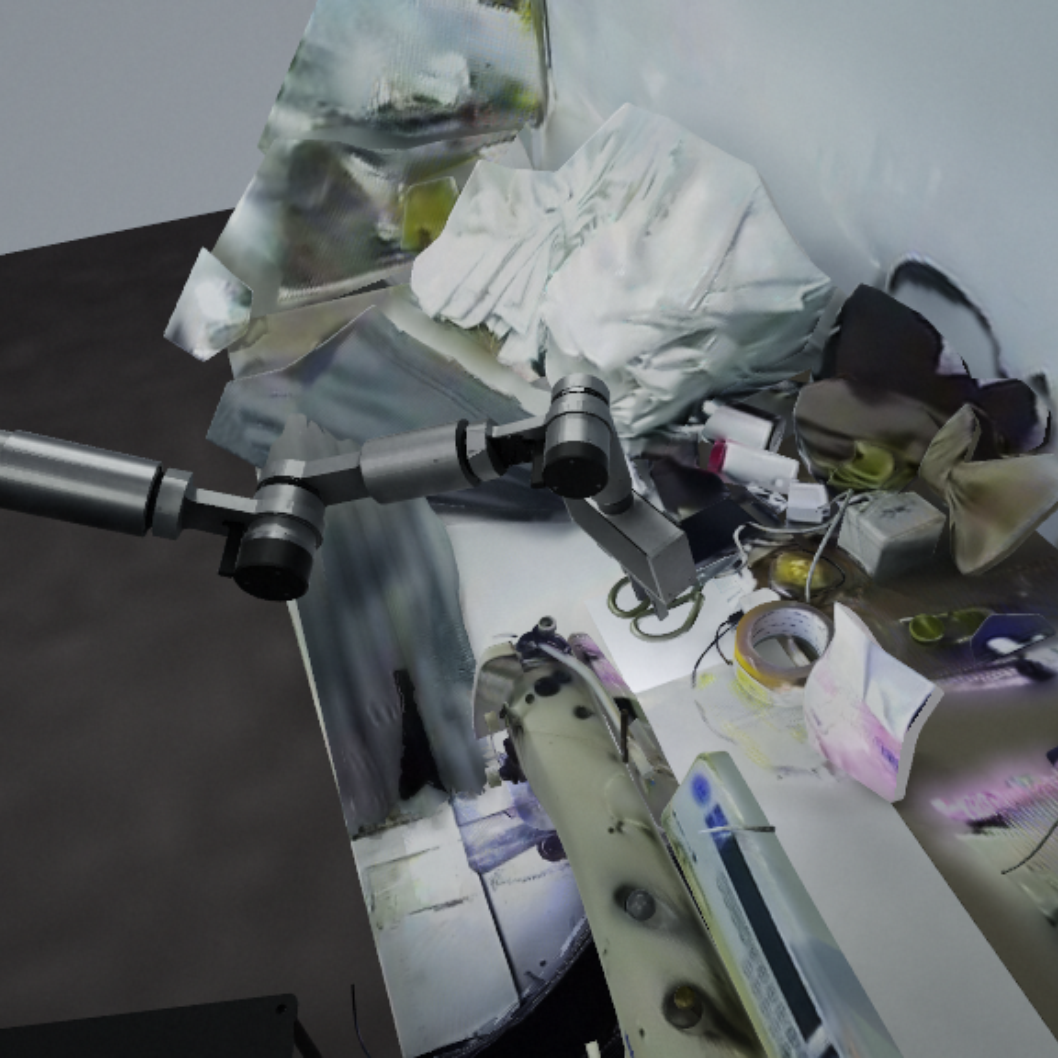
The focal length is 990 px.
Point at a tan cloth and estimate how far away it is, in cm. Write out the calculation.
Pixel: (981, 489)
Edges: (935, 435), (1028, 536)
Apparent span = √((1028 − 935)² + (536 − 435)²) = 137 px
Actual span ≈ 15.6 cm
Depth = focal length × actual span ÷ apparent span = 990 × 15.6 ÷ 137 = 112.7 cm
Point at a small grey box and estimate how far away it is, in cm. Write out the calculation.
Pixel: (875, 548)
Edges: (837, 549), (944, 523)
Apparent span = √((944 − 837)² + (549 − 523)²) = 110 px
Actual span ≈ 12.7 cm
Depth = focal length × actual span ÷ apparent span = 990 × 12.7 ÷ 110 = 114.3 cm
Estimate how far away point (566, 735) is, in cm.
77.3
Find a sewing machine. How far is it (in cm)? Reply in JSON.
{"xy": [761, 1003], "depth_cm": 59.9}
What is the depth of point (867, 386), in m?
1.23
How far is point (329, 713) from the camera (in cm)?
106.8
